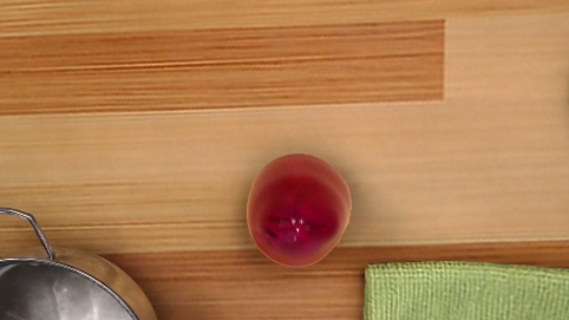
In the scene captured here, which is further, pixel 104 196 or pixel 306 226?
pixel 104 196

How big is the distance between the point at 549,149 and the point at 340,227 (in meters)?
0.093

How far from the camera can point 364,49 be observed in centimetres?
26.3

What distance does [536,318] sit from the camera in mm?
280

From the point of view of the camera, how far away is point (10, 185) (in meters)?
0.279

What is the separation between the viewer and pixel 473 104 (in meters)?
0.268

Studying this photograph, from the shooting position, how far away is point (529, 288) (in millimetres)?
277

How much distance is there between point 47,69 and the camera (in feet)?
0.876

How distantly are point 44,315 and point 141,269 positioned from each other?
48 mm

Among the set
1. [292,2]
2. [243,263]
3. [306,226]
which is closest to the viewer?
[306,226]

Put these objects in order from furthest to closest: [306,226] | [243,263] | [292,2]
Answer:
[243,263] > [292,2] > [306,226]

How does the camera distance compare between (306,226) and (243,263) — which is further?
(243,263)

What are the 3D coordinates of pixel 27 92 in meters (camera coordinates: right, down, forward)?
(-0.102, -0.027, 0.269)

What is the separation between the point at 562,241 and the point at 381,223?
75 millimetres

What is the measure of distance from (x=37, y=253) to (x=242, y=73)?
0.110 m

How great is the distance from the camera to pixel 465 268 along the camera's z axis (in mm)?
275

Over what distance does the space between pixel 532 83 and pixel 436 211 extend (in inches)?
2.46

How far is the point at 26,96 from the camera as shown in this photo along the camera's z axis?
0.885 ft

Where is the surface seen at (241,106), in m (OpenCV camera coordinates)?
(-0.017, -0.021, 0.269)

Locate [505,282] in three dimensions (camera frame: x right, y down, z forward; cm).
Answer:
(9.0, 5.0, 27.6)

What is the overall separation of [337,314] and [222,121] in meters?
0.097

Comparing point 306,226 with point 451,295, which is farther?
point 451,295

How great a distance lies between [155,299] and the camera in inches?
11.43
